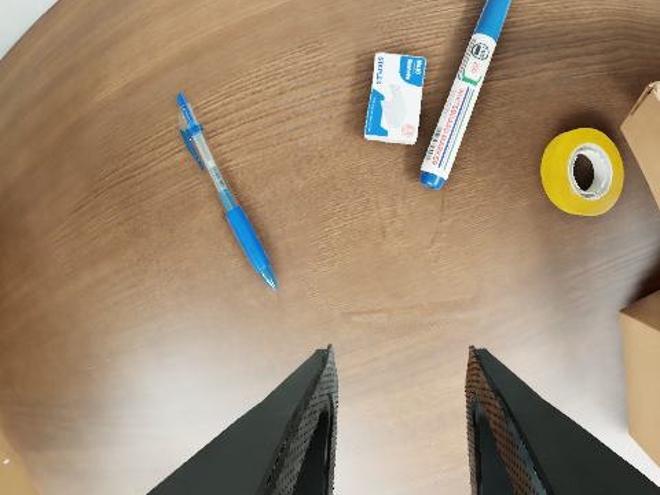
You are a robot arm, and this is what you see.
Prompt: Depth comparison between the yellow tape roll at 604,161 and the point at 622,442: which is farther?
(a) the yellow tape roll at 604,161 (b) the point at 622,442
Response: (b) the point at 622,442

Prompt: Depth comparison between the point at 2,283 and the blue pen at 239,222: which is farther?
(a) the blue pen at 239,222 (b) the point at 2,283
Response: (b) the point at 2,283

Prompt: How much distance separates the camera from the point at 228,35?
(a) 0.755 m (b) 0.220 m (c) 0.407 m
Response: (b) 0.220 m

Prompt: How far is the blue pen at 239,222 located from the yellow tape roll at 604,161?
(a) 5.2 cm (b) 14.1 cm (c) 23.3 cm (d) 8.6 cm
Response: (c) 23.3 cm

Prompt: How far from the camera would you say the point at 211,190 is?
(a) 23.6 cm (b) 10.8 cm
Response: (a) 23.6 cm

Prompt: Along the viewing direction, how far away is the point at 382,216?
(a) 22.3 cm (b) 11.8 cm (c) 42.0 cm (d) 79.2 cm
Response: (a) 22.3 cm

